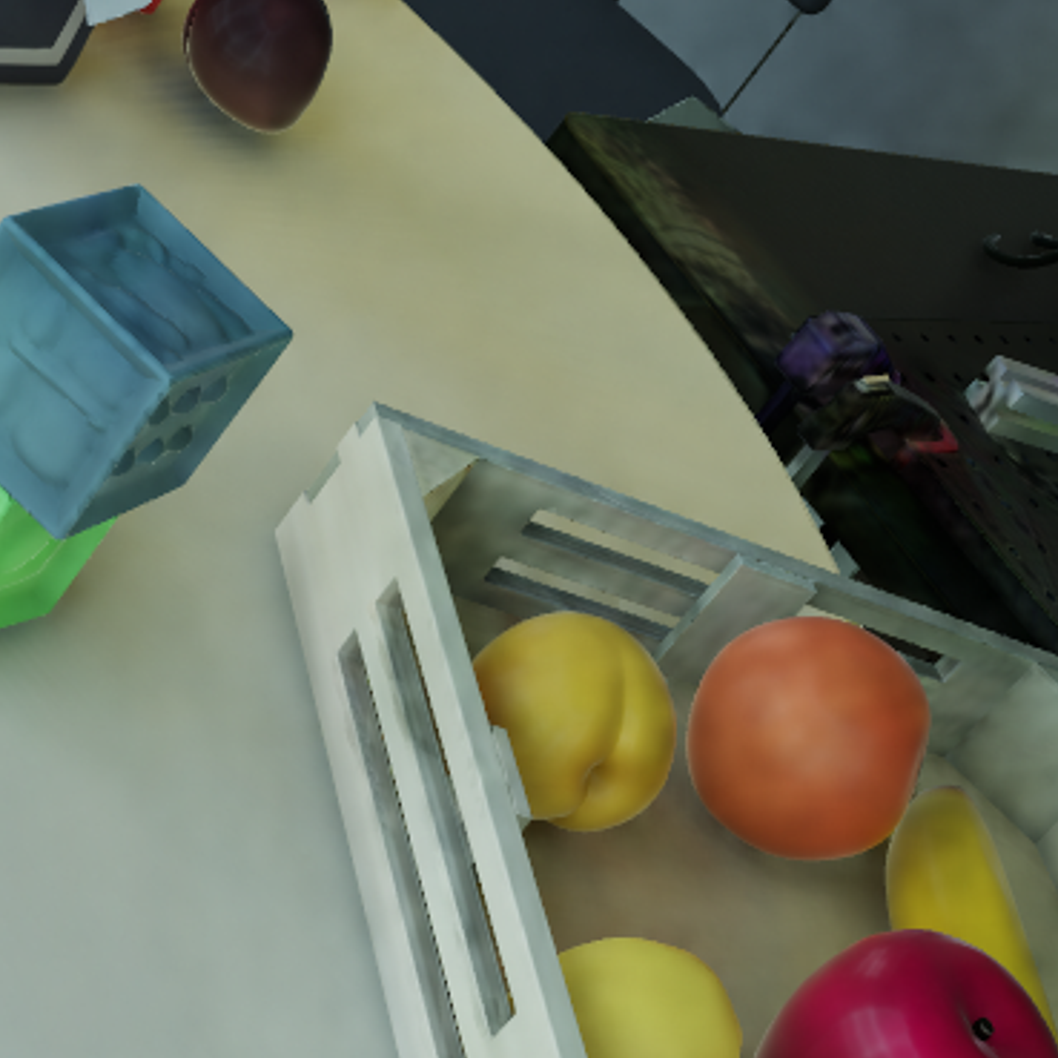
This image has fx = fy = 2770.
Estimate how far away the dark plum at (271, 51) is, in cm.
94.2
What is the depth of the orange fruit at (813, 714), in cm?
80.9
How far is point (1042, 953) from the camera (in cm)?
89.1
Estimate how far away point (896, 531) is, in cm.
114.8
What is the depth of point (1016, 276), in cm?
145.5
